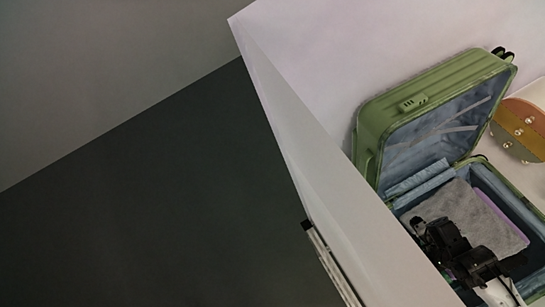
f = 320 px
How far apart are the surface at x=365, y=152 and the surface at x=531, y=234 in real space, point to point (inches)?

Approximately 25.8 in.

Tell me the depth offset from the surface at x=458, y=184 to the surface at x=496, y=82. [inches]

Approximately -6.4 in.

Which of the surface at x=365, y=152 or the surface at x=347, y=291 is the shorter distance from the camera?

The surface at x=365, y=152.

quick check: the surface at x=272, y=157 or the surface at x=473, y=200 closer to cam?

The surface at x=473, y=200.

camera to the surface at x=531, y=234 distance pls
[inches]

Approximately 39.9 in.

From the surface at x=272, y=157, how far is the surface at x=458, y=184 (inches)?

Approximately 53.2 in.

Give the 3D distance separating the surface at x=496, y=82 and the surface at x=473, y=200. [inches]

Approximately 14.5 in.

